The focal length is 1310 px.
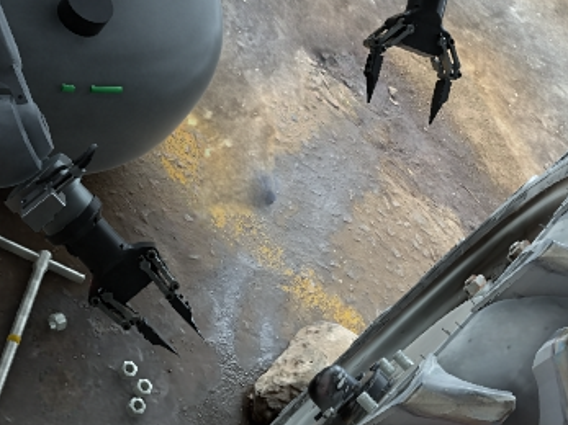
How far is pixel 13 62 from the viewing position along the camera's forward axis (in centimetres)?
137.9

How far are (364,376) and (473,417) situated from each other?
0.463 m

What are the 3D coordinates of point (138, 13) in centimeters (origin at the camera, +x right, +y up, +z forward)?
(-18.4, 25.2, 167.4)

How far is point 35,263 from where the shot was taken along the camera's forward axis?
171.9 centimetres

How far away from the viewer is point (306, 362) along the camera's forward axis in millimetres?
1803

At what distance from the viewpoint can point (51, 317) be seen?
5.546 feet

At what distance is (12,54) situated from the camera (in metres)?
1.374

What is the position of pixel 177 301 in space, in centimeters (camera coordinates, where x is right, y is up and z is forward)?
(-11.5, -9.7, 144.7)

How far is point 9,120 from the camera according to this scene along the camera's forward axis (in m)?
1.350

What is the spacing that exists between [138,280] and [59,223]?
0.351ft

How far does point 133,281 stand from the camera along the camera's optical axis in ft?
4.702

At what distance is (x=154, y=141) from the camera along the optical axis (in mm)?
1765

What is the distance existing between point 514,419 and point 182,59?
2.904ft

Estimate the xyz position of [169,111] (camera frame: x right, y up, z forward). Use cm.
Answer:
(-14.7, 13.0, 170.8)

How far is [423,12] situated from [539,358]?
0.776 m

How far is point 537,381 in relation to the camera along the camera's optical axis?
0.938 metres
